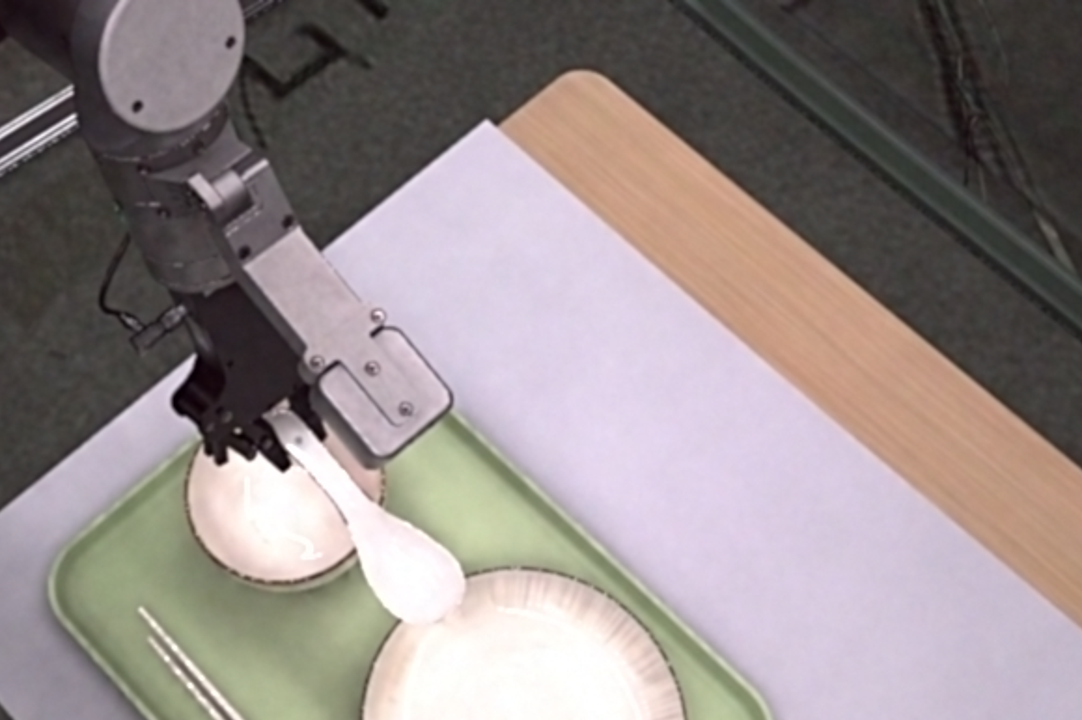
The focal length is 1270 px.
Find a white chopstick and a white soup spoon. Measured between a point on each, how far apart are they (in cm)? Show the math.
White chopstick: pixel (209, 687), depth ≈ 73.2 cm
White soup spoon: pixel (387, 549), depth ≈ 66.4 cm
Offset in the image plane ≈ 13.2 cm
Depth offset = 73.2 - 66.4 = 6.8 cm
Straight-line distance = √(offset in the image plane² + depth offset²) = √(13.2² + 6.8²) = 14.8 cm
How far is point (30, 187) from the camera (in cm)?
162.0
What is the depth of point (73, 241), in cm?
159.0
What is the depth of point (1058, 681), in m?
0.75
